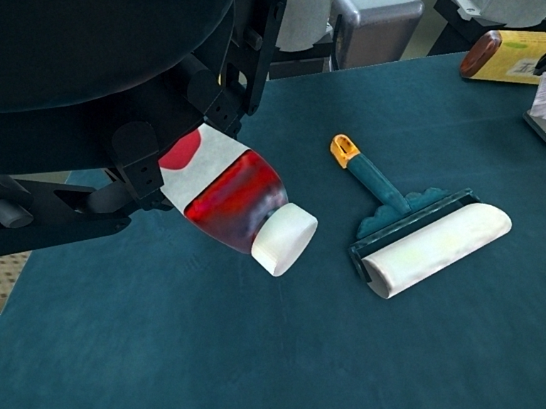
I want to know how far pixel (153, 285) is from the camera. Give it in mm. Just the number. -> 210
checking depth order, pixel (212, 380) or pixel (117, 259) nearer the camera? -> pixel (212, 380)
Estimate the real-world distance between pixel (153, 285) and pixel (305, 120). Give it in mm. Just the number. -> 363
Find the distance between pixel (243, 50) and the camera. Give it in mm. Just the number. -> 79
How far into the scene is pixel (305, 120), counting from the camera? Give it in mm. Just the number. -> 315
